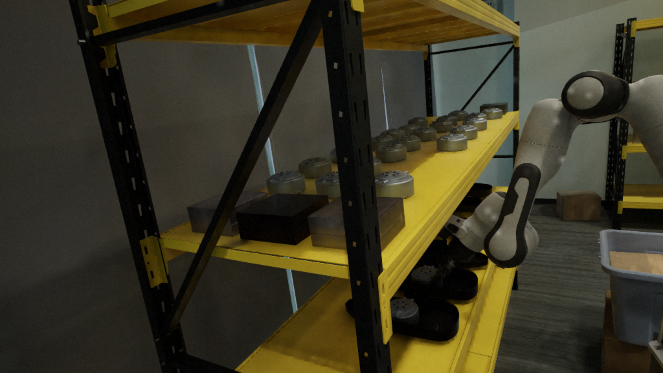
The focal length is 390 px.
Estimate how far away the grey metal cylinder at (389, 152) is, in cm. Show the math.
True size ≈ 9.2 cm
Edge pixels: (375, 152), (406, 152)
Apparent size = 406 - 375 = 31 px
Distance = focal length × true size / apparent size = 390 × 9.2 / 31 = 115.7 cm
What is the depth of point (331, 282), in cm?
134.9
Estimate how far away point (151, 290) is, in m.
0.765
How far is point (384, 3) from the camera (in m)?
0.912
